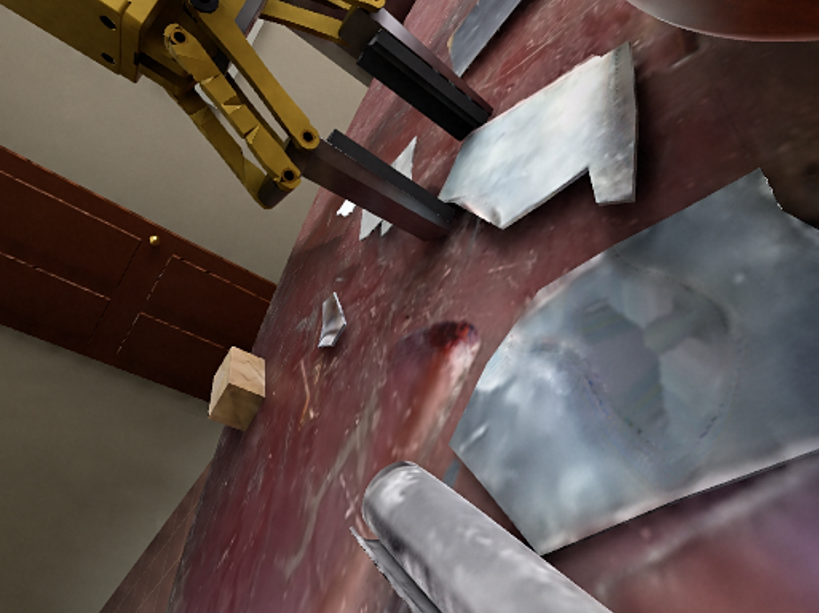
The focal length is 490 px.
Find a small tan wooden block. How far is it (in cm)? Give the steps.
Location: (241, 372)
Edges: (226, 424), (251, 354)
Size in the image = sqrt((251 - 226)**2 + (424 - 354)**2) = 74 px
Actual size ~ 5.7 cm
Distance = focal length * actual size / size in the image = 490 * 5.7 / 74 = 37.7 cm
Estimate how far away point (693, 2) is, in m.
0.087
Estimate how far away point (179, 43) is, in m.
0.170
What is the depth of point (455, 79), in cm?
23.5
